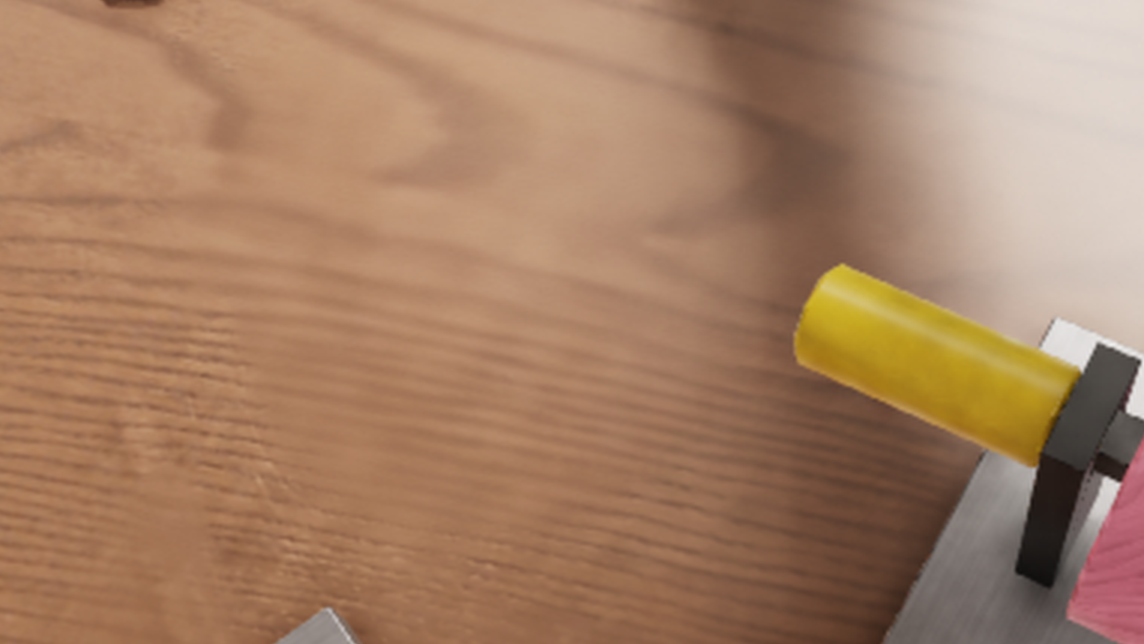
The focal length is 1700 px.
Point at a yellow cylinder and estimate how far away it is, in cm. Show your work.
Location: (875, 322)
Opposite edges: (805, 305), (1056, 418)
Size in pixels = sqrt((1056 - 805)^2 + (418 - 305)^2) = 275 px
True size: about 5.9 cm
Depth = focal length * true size / size in pixels = 1700 * 5.9 / 275 = 36.5 cm
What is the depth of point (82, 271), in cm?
49.8
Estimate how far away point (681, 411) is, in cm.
46.4
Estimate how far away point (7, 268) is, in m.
0.501
